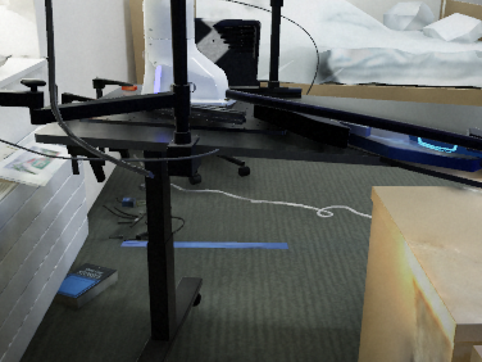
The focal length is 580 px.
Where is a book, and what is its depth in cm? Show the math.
Pixel: (76, 295)
Endpoints: (57, 302), (106, 267)
Size in the image = sqrt((106 - 57)^2 + (302 - 267)^2) = 60 px
Real size ≈ 21.0 cm
Distance = focal length * real size / size in the image = 580 * 21.0 / 60 = 203.0 cm
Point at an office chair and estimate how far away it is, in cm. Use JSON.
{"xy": [240, 25], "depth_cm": 299.6}
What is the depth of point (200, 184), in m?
3.040
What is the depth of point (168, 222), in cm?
155.6
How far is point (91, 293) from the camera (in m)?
1.962
